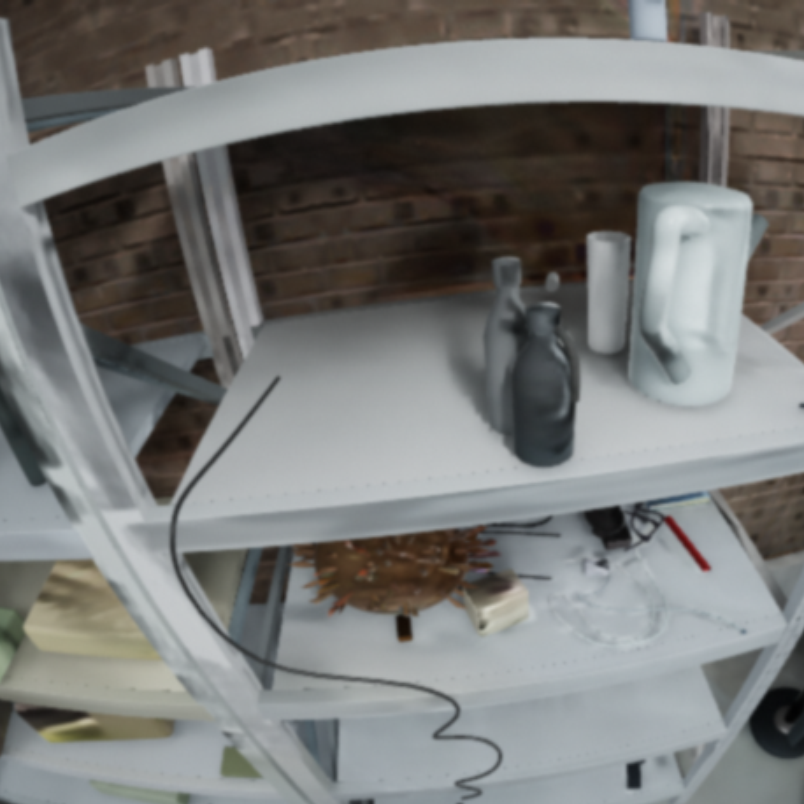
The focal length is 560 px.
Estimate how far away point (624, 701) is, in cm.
117.4
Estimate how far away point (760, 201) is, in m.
1.09
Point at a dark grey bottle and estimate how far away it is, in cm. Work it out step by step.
Pixel: (534, 432)
Endpoints: (545, 301), (545, 466)
Size in the image = 466 - 301 = 165 px
Actual size ≈ 17.5 cm
Depth = focal length * actual size / size in the image = 560 * 17.5 / 165 = 59.4 cm
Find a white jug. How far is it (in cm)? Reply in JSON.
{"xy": [689, 329], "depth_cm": 61.9}
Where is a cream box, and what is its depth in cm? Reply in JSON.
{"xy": [499, 601], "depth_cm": 86.9}
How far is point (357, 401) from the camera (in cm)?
76.5
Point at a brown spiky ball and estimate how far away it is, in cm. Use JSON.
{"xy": [373, 567], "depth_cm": 80.1}
